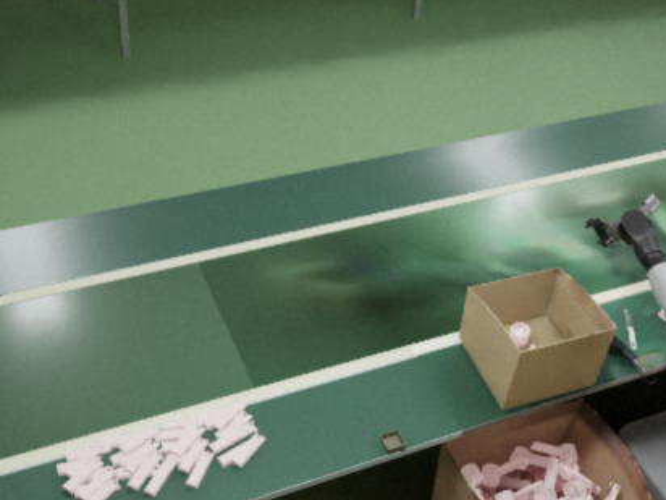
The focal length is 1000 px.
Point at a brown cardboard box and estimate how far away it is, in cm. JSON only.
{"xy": [577, 327], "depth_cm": 305.8}
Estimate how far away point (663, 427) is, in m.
3.569
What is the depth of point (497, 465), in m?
3.397
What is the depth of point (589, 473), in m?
3.384
